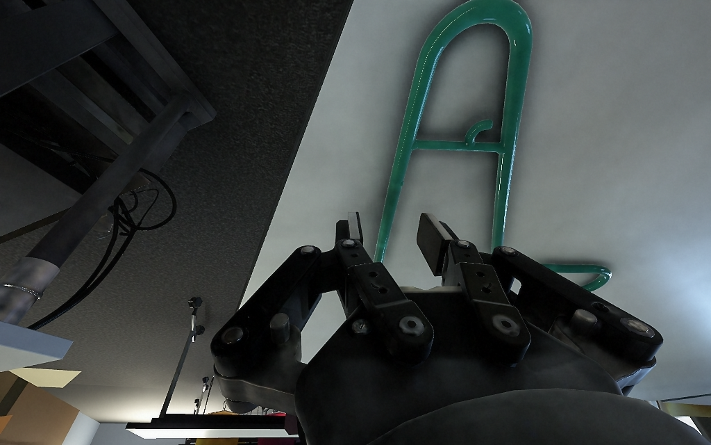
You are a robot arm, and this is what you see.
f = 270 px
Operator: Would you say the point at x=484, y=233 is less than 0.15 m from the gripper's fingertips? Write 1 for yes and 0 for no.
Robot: 1
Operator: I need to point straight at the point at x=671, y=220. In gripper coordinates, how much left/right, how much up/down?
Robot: right 0.221 m; down 0.013 m
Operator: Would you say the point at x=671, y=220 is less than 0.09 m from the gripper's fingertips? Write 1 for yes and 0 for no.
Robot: 0
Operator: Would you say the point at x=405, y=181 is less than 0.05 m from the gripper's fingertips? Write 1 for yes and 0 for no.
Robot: 1
